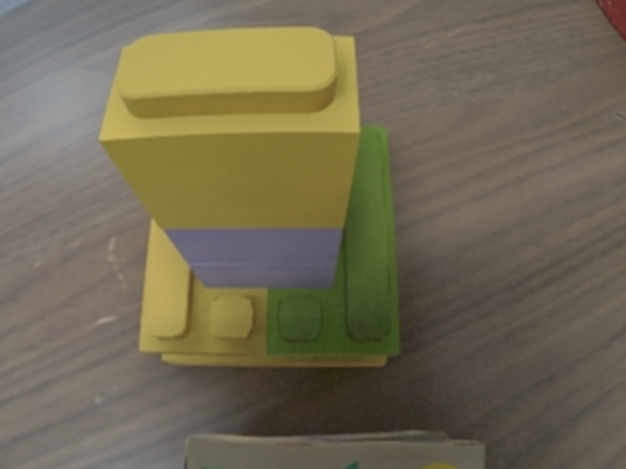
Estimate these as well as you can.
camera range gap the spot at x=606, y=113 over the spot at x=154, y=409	45 mm.
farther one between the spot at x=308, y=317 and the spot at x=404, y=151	The spot at x=404, y=151.
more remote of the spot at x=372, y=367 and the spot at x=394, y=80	The spot at x=394, y=80.
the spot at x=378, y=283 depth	115 mm.
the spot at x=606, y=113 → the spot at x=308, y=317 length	163 mm.
